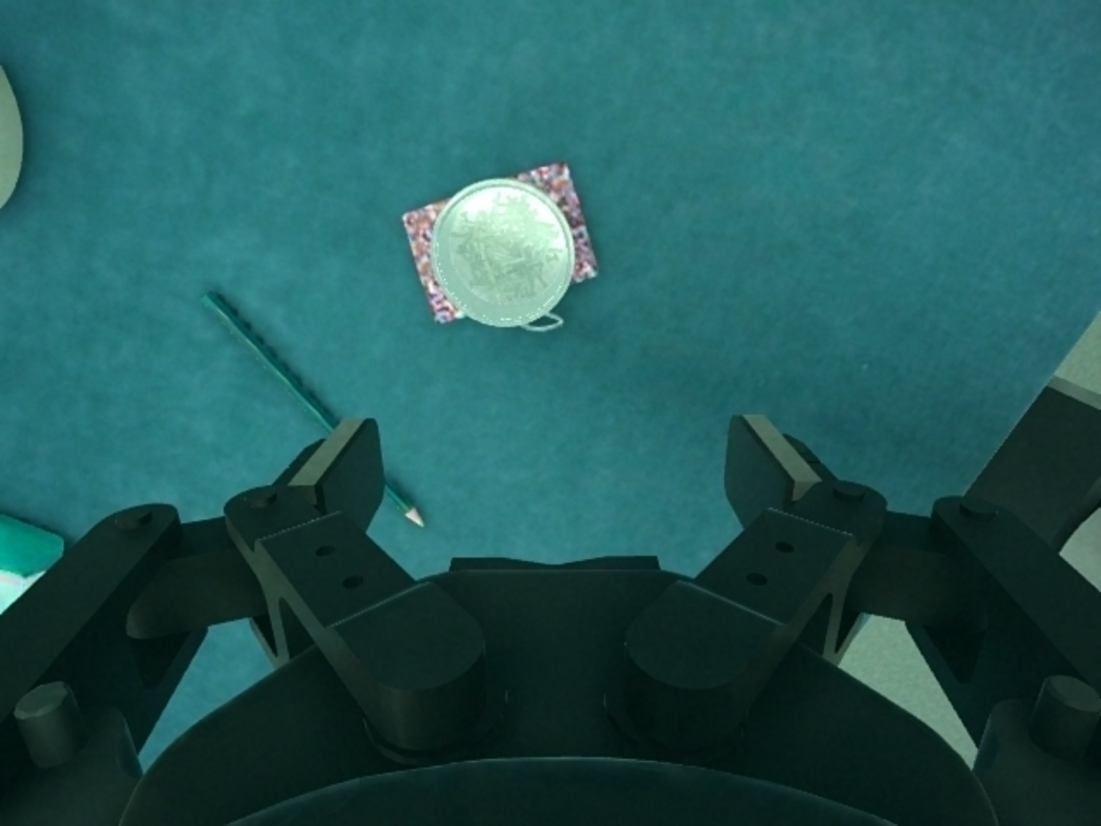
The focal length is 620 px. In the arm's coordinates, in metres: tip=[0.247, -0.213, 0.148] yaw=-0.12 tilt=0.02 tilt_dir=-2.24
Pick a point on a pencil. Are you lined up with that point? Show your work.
Pencil: pixel (229, 324)
Spot straight below the gripper: (555, 302)
Gap right in the picture ≈ -0.166 m
Gap up in the picture ≈ -0.009 m
Picture right, in the arm's axes = (cos(yaw), sin(yaw)) = (cos(-0.12), sin(-0.12)) = (0.993, -0.120)
Picture up, in the arm's axes = (-sin(yaw), cos(yaw)) = (0.120, 0.993)
Move = gap right × picture right + gap up × picture up = -0.166 × (0.993, -0.120) + (-0.009) × (0.120, 0.993) = (-0.166, 0.011) m
Target = tip + move = (0.247, -0.213) + (-0.166, 0.011) = (0.081, -0.202) m
Length of the move = √((-0.166)² + 0.011²) = 0.166 m
Lined up (within 0.02 m)? 0.166 ≥ 0.02, so no
